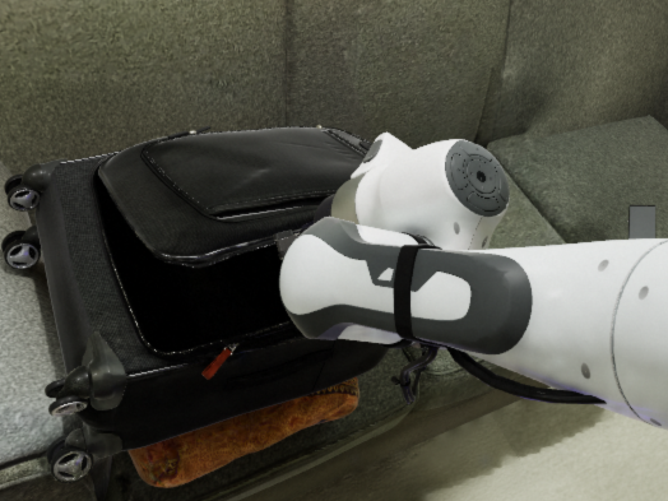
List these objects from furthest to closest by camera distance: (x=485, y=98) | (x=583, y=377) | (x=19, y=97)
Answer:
(x=485, y=98)
(x=19, y=97)
(x=583, y=377)

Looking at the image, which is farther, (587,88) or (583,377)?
(587,88)

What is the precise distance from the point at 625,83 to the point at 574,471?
108.3 centimetres

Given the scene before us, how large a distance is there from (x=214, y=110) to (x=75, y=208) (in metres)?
0.523

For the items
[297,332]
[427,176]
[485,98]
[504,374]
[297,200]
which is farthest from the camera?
[485,98]

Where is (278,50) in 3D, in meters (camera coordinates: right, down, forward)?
(-0.112, -0.406, 1.523)

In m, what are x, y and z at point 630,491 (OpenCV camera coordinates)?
(0.774, 0.629, 1.950)

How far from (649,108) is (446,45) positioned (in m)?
0.875

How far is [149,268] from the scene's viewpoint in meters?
1.180

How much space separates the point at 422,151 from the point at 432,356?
0.574 feet

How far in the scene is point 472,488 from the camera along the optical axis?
1855mm

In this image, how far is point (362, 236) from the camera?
587mm

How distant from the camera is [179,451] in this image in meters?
1.136

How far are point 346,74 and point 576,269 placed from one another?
1.253 metres

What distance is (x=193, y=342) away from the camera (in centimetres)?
113.9

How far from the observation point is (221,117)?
1528mm

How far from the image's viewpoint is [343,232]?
579mm

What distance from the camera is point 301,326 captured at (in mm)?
601

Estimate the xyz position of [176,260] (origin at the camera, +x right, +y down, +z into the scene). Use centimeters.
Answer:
(-17.8, 1.1, 86.5)

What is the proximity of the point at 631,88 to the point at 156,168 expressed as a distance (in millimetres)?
1617

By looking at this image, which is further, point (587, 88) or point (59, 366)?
point (587, 88)

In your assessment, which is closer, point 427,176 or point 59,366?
point 427,176

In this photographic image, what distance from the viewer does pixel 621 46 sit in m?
2.014
